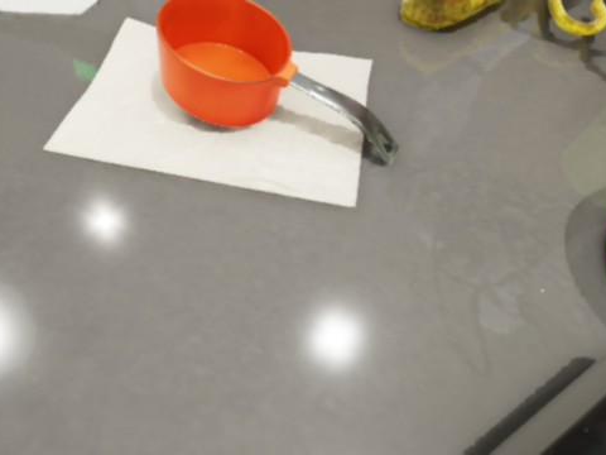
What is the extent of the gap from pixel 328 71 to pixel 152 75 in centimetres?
11.3

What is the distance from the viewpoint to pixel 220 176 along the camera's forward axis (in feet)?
0.812

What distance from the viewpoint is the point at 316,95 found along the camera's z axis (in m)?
0.255

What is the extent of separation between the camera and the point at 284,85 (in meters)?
0.256

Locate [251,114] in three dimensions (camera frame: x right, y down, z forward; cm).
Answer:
(-2.9, -6.3, 26.3)

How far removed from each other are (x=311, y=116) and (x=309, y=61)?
0.184 feet

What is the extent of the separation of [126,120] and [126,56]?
0.054 m

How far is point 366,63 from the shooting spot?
0.321 meters

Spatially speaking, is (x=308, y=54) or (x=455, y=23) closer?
(x=308, y=54)

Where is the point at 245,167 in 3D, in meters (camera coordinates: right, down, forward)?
(-0.031, -0.032, 0.253)

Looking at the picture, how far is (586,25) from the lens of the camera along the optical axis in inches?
13.61

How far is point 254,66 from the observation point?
0.974 ft

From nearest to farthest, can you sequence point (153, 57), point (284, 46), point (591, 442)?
1. point (591, 442)
2. point (284, 46)
3. point (153, 57)

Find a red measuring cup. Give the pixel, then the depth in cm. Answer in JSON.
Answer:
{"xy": [250, 63], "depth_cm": 29.7}

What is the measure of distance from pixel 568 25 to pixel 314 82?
0.690ft

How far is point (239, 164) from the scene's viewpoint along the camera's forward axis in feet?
0.834

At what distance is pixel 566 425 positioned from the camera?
122 mm

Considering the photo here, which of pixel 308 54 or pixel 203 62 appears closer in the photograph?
pixel 203 62
